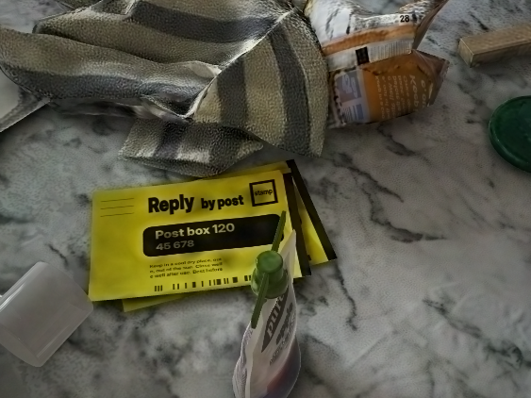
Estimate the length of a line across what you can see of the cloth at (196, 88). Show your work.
True size ≈ 24.8 cm
Endpoints: (22, 88), (328, 88)
Size in the image = 328 − 22 = 306 px
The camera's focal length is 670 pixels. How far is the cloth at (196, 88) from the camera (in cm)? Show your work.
Distance from the camera = focal length × true size ÷ size in the image = 670 × 24.8 ÷ 306 = 54.3 cm
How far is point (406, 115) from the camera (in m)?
0.562
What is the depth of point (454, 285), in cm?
46.4
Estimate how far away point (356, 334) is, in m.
0.440
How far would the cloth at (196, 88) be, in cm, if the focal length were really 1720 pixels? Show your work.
Distance from the camera = focal length × true size ÷ size in the image = 1720 × 24.8 ÷ 306 = 139.4 cm
